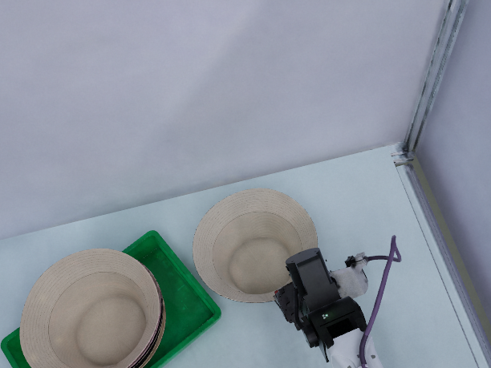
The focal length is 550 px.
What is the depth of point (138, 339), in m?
1.061
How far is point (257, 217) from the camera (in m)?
1.168
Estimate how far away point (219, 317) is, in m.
1.088
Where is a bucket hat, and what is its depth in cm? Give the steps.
Pixel: (68, 334)
Endpoints: (21, 316), (158, 316)
Apparent size = 158 - 21 = 137 px
True size ≈ 24.4 cm
Depth = focal length * true size / apparent size = 550 * 24.4 / 137 = 98.0 cm
